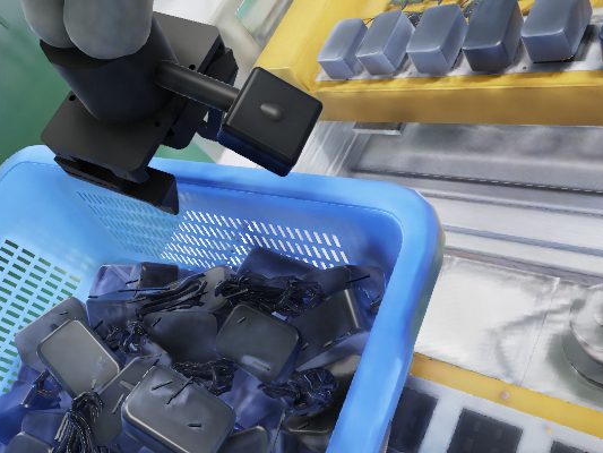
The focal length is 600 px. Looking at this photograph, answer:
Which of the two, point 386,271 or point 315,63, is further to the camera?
point 315,63

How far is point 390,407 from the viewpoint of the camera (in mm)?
277

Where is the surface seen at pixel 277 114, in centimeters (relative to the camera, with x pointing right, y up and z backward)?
(-1.2, 5.6, -30.1)

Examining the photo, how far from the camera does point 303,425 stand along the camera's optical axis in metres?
0.336

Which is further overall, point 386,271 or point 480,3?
point 480,3

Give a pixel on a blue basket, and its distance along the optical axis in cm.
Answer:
(199, 391), 34.4 cm

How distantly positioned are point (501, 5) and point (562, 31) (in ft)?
0.248

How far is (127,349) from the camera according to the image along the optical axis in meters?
0.403

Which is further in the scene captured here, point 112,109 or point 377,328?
point 112,109

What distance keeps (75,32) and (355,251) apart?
0.648 ft

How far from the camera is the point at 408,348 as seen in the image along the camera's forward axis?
0.285 m

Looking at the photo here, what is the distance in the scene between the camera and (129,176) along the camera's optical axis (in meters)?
0.320

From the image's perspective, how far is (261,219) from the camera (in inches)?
15.74

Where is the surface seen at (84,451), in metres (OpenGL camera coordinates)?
(-0.134, -0.139, -0.375)

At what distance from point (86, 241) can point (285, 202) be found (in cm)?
28.8

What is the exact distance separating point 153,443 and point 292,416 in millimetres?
78

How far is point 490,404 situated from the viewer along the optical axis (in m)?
0.363

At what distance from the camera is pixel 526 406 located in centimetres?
35.1
